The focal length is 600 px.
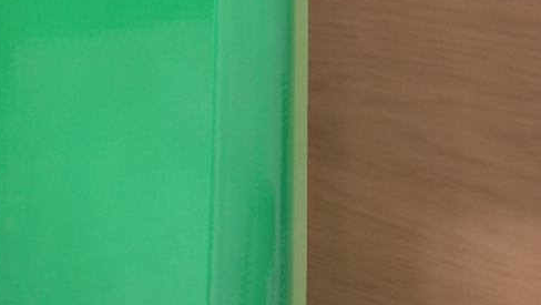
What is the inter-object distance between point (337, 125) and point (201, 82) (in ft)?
0.197

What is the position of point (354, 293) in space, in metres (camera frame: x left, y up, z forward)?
(-0.034, -0.057, 0.241)

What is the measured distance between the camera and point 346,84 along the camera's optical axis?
253mm

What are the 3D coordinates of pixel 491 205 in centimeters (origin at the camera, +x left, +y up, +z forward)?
(-8.5, -2.0, 23.0)

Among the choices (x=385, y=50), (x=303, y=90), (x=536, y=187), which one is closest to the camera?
(x=303, y=90)

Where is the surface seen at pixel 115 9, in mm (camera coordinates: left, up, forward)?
(66, 61, 255)

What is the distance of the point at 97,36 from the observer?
0.256m

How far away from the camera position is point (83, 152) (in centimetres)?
25.0

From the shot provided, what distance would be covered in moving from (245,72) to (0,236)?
0.673 feet

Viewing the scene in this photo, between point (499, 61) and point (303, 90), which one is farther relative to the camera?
point (499, 61)

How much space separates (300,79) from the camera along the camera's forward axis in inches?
3.91

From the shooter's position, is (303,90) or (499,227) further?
(499,227)

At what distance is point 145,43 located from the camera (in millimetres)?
247

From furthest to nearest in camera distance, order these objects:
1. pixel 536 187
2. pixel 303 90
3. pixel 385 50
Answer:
pixel 385 50
pixel 536 187
pixel 303 90

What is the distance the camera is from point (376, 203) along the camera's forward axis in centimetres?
24.3

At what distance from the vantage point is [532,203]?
22.6cm

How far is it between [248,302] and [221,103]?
3.1 centimetres

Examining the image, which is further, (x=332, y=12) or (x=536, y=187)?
(x=332, y=12)

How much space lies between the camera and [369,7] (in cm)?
25.5

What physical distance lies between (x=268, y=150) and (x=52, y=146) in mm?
189

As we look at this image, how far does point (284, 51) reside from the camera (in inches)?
3.71

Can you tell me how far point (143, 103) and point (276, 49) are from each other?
0.522 ft

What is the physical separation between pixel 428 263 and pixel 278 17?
16.5cm
